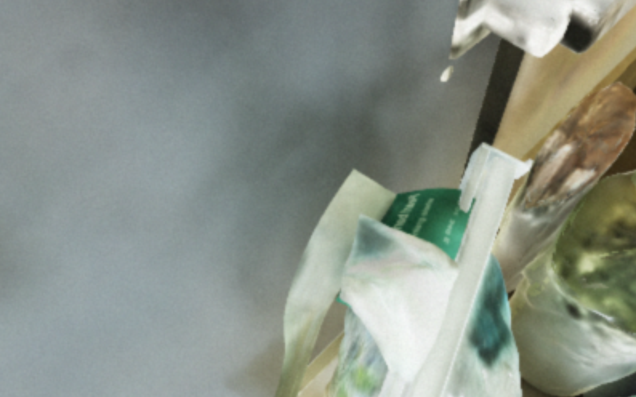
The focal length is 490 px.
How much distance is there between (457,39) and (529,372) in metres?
0.226

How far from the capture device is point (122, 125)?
11.2 centimetres

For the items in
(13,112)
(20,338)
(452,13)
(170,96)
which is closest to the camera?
(13,112)

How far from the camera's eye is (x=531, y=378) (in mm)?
306

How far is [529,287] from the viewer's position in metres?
0.259

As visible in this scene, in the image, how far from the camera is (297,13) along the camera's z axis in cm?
12.3

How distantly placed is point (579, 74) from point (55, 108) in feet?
1.123

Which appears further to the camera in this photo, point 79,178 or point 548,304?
point 548,304

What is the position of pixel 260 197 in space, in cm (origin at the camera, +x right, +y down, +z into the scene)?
(-1.9, 0.0, 16.7)

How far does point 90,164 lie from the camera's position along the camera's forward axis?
114mm

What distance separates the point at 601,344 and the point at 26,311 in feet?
0.753

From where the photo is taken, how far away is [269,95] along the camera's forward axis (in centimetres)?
13.7

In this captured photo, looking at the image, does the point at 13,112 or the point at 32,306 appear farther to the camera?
the point at 32,306

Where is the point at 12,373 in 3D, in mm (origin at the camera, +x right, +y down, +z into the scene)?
(-83, 48, 143)

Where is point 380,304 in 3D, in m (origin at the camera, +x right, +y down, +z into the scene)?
(0.015, 0.025, 0.114)

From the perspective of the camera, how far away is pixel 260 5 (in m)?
0.114

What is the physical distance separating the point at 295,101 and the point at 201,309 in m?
0.092

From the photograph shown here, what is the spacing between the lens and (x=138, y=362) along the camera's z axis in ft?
0.606

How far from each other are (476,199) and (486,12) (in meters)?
0.083

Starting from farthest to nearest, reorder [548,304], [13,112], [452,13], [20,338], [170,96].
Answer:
[548,304], [452,13], [20,338], [170,96], [13,112]

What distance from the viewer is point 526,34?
0.572 ft

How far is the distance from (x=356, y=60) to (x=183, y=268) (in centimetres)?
8.7

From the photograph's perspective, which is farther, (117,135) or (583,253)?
(583,253)
